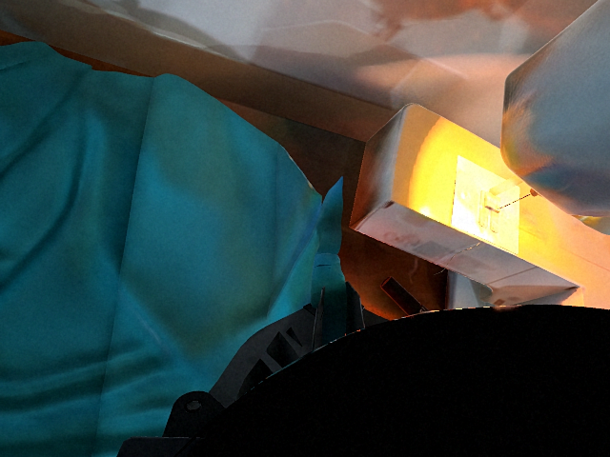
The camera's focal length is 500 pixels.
Prompt: What is the Euclidean distance between pixel [52, 295] and the black cylinder at [405, 303]? (in cm)
Response: 25.0 cm

Prompt: In this picture, how far from the camera is the black cylinder at [405, 303]? (in cm)
Response: 39.3 cm

Prompt: how far away is pixel [383, 184] from the camera in this shot
(in cm)
Response: 33.0 cm

Prompt: how far between pixel [369, 450] and pixel [541, 171]
(in cm)
Response: 26.0 cm

